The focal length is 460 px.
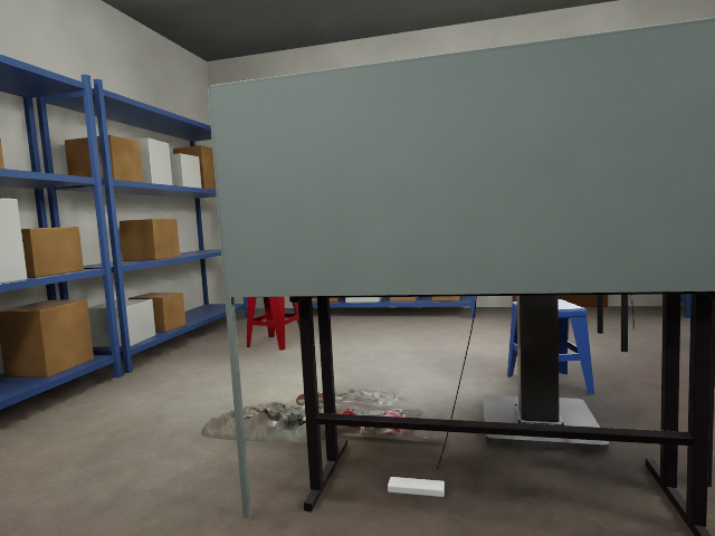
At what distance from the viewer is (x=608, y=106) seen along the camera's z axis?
1171mm

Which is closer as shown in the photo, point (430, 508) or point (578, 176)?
point (578, 176)

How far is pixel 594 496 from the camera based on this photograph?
1586 mm

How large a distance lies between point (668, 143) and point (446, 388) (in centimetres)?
182.6

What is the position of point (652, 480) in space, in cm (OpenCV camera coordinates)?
(106.1, 76.4, 165.8)

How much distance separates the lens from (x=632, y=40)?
1142 millimetres

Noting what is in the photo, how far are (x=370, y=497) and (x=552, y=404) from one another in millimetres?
928

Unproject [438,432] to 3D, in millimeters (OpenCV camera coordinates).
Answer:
(370, 754, 2111)

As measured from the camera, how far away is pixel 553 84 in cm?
119.5

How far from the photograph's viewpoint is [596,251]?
1.216m

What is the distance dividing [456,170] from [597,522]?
1188 mm

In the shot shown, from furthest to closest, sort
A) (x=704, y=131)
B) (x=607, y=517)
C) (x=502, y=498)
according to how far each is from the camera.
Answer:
(x=502, y=498), (x=607, y=517), (x=704, y=131)

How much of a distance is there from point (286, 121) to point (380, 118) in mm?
284

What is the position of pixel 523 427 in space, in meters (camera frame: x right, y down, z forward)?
(0.528, 0.506, 1.468)

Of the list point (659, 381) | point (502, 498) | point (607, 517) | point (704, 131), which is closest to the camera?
point (704, 131)

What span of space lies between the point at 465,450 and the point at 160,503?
3.942 ft

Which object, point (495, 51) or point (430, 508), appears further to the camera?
point (430, 508)

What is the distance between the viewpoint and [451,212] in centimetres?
129.1

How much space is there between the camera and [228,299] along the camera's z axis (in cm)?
148.7

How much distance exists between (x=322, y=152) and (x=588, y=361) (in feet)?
6.249

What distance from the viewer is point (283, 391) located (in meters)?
2.736

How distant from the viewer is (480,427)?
1492 mm

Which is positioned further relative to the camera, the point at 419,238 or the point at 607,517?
the point at 607,517
